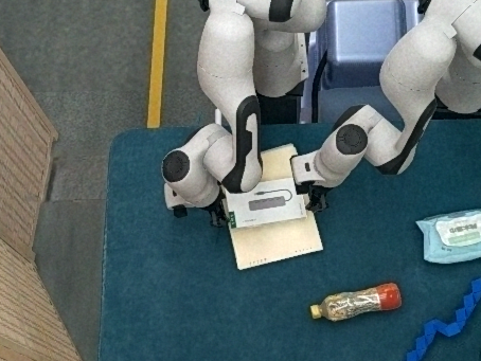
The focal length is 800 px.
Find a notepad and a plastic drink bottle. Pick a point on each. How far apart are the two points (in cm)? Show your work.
Notepad: pixel (284, 246), depth ≈ 200.4 cm
Plastic drink bottle: pixel (376, 296), depth ≈ 188.7 cm
Difference in the image plane ≈ 23.4 cm
Depth difference = 200.4 − 188.7 = 11.7 cm
Total distance = √(difference in the image plane² + depth difference²) = √(23.4² + 11.7²) = 26.2 cm
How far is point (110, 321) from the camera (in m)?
1.988
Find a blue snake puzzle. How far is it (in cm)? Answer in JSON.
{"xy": [441, 328], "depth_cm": 187.8}
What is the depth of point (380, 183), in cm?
204.2
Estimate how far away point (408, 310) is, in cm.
192.6
